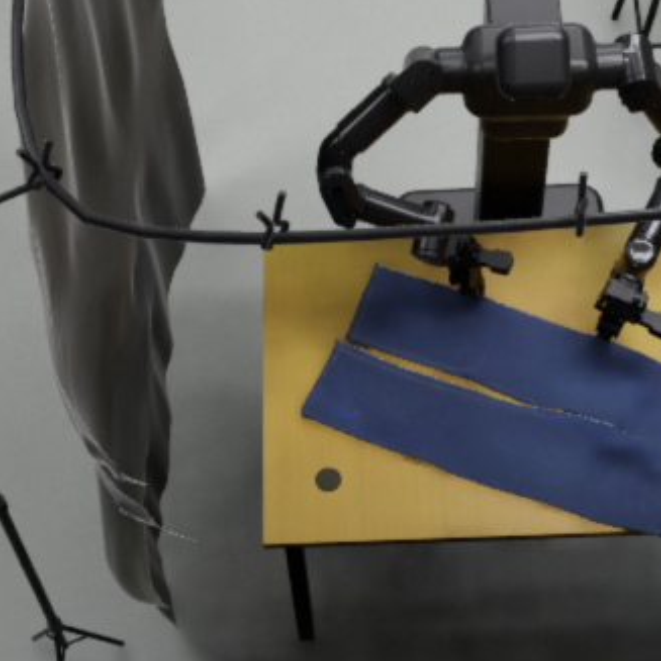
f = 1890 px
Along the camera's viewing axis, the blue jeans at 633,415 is 4.26 metres out.
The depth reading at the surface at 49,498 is 5.06 metres.
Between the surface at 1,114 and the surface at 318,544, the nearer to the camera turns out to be the surface at 318,544.
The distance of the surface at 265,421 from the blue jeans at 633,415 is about 0.83 metres.
